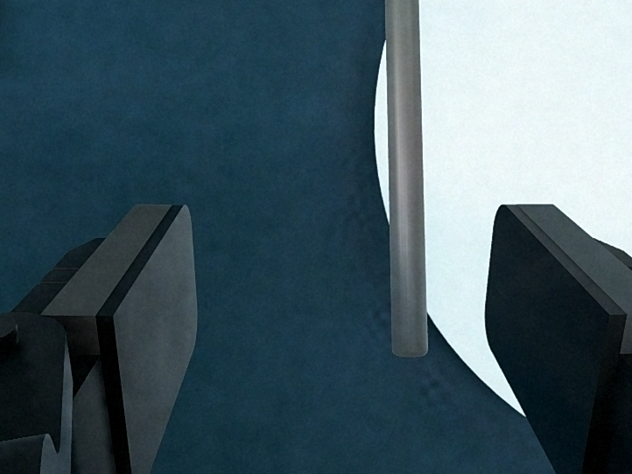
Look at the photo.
1. Tell me if the tool tip is pointed at the point at (416, 336) with no more than 3 cm of miss. (Y/N)
Y
2. Tell me if the tool tip is pointed at the point at (394, 312) with no more than 2.7 cm of miss. (Y/N)
Y
3. Give the horizontal offset in the image from the fingertips to the thin stick at pixel (407, 277).
From here, 1.1 cm to the right.
4. How far ahead of the fingertips is the point at (416, 336), measured along the gripper's pointing direction?
Roughly 1.0 cm.
